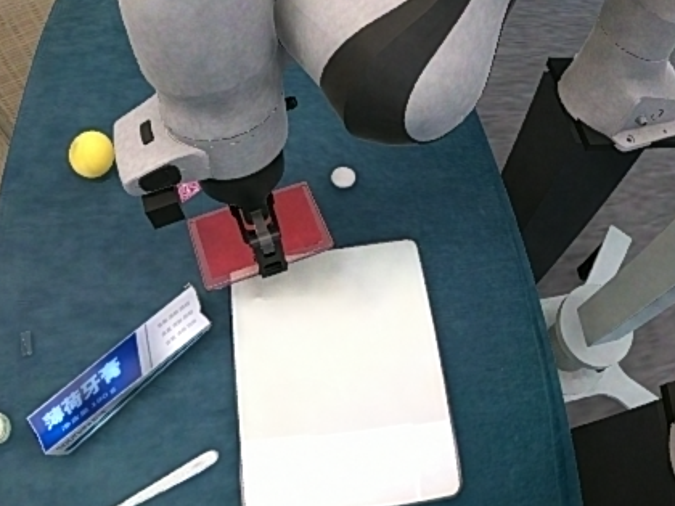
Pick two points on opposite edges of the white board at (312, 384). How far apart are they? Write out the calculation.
True size ≈ 22.3 cm
Edges: (234, 396), (445, 366)
Apparent size = √((445 − 234)² + (396 − 366)²) = 213 px
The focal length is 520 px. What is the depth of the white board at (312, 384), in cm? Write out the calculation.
Distance = focal length × true size ÷ apparent size = 520 × 22.3 ÷ 213 = 54.4 cm
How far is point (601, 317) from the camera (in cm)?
78.3
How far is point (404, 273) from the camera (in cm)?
56.5
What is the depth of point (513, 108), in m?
1.552
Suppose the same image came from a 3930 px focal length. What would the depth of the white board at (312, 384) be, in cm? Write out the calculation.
Distance = focal length × true size ÷ apparent size = 3930 × 22.3 ÷ 213 = 411.5 cm
